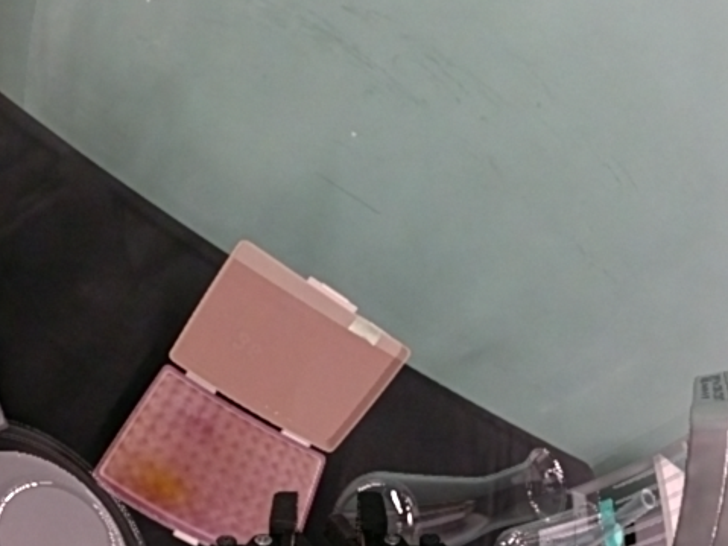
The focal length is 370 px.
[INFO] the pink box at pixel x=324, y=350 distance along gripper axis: 4.1 in
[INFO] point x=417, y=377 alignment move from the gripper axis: right 3.7 in, then down 0.6 in
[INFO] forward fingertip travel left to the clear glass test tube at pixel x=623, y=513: 2.3 in
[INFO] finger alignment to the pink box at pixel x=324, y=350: left 0.0 in, then up 1.6 in
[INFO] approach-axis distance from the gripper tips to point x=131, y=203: 7.3 in
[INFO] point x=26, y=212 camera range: 9.0 in
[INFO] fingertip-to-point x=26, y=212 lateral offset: left 9.6 in
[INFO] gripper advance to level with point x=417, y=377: 9.8 in
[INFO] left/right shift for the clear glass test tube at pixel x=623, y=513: right 8.5 in
